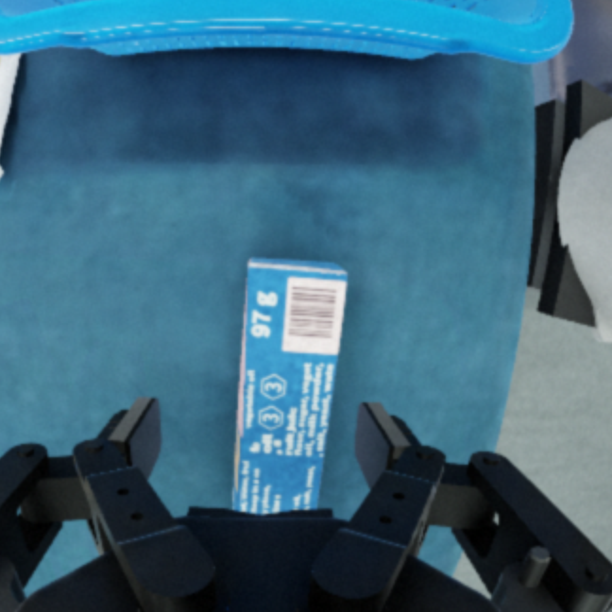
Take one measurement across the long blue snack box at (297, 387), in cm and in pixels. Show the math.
Real size ≈ 4.7 cm
Endpoints: (239, 384), (332, 390)
Size in pixels = √((332 − 239)² + (390 − 384)²) = 93 px
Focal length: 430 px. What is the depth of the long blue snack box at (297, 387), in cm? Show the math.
Distance from the camera = focal length × real size ÷ size in pixels = 430 × 4.7 ÷ 93 = 21.7 cm
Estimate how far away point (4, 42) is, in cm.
11.6
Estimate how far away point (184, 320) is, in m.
0.25
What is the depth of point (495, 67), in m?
0.21
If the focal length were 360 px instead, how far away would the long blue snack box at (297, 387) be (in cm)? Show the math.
Distance from the camera = focal length × real size ÷ size in pixels = 360 × 4.7 ÷ 93 = 18.2 cm
